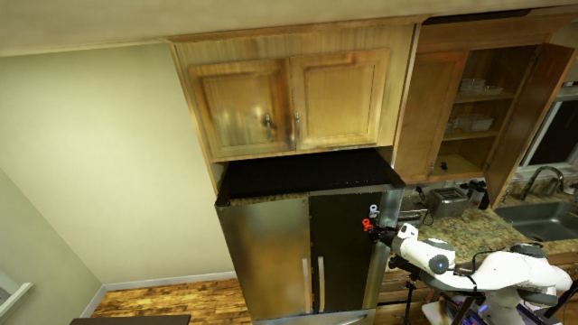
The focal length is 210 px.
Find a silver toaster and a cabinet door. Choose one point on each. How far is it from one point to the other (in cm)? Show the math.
Silver toaster: at (449, 199), depth ≈ 182.5 cm
Cabinet door: at (322, 107), depth ≈ 98.1 cm
Offset across the image ≈ 133.4 cm
Depth offset = 182.5 - 98.1 = 84.4 cm
Straight-line distance = √(offset across the image² + depth offset²) = √(133.4² + 84.4²) = 157.9 cm
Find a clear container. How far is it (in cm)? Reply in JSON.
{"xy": [480, 123], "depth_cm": 147.7}
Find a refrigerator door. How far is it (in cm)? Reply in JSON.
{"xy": [344, 255], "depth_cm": 122.2}
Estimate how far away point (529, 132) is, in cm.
106.5
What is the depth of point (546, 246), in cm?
159.6
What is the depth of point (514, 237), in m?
1.676
